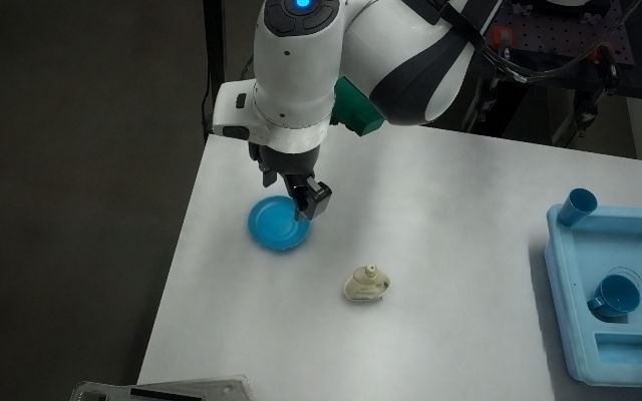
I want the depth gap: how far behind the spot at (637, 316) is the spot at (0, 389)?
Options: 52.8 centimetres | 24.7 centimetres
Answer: 52.8 centimetres
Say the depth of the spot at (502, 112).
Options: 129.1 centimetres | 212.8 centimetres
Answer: 129.1 centimetres
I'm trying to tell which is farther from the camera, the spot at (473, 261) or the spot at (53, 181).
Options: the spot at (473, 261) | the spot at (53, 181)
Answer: the spot at (53, 181)
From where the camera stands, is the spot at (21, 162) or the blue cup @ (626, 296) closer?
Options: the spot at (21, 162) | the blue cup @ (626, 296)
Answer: the blue cup @ (626, 296)
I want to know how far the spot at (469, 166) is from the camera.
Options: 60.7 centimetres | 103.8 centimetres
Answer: 103.8 centimetres
